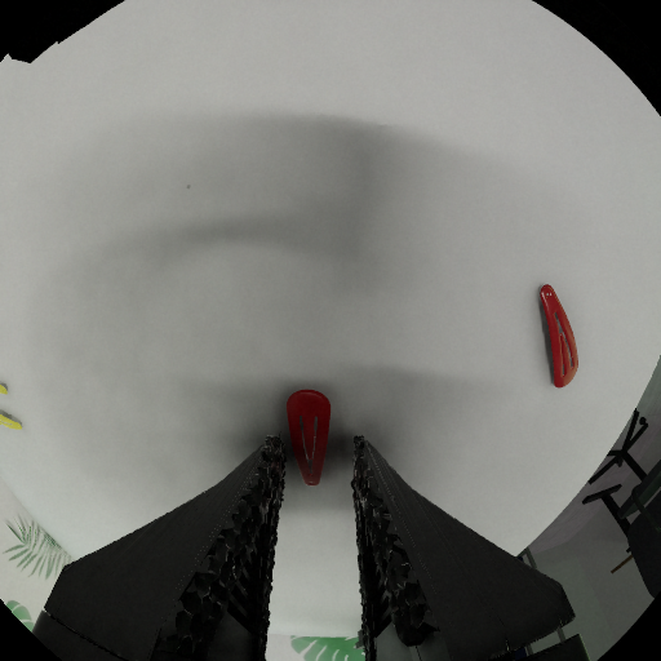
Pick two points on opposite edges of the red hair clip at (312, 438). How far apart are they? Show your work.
Real span: about 1.1 cm
Endpoints: (290, 438), (327, 438)
Apparent span = 327 - 290 = 37 px
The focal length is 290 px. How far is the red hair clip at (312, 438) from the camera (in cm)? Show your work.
Distance from the camera = focal length * real span / apparent span = 290 * 1.1 / 37 = 8.6 cm
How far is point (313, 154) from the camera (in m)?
0.060
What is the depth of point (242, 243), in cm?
6.8
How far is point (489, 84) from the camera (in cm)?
5.0
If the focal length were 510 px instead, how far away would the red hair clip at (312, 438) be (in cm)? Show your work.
Distance from the camera = focal length * real span / apparent span = 510 * 1.1 / 37 = 15.2 cm
